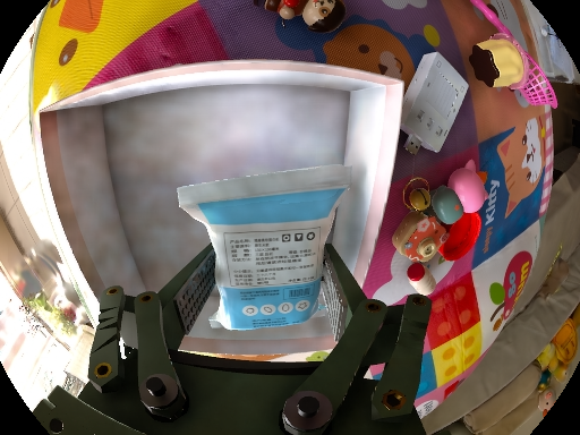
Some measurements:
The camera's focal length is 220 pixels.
**Question:** distance camera the white usb charger at column 428, row 111
In cm, please. Format: JSON
**Answer:** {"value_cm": 13.2}

**Question:** What's the depth to the small white toy bottle at column 428, row 286, in cm? Format: JSON
**Answer:** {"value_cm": 21.1}

**Question:** Can you tell if the surface at column 263, row 317 is closer to the camera than the surface at column 197, row 332? Format: JSON
**Answer:** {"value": true}

**Question:** What is the distance between the camera and the yellow pudding toy at column 485, row 57, in cm? Format: JSON
**Answer:** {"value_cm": 10.0}

**Question:** Not the pixel distance, the real one: how far is the small white toy bottle at column 428, row 286 from the yellow pudding toy at column 485, row 57, in cm? Format: JSON
**Answer:** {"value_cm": 24.1}

**Question:** depth of the pink toy piglet at column 445, row 202
In cm, please. Format: JSON
**Answer:** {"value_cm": 16.5}

**Question:** At what distance from the camera does the surface at column 323, row 87 appear, in cm? Format: JSON
**Answer:** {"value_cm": 13.5}

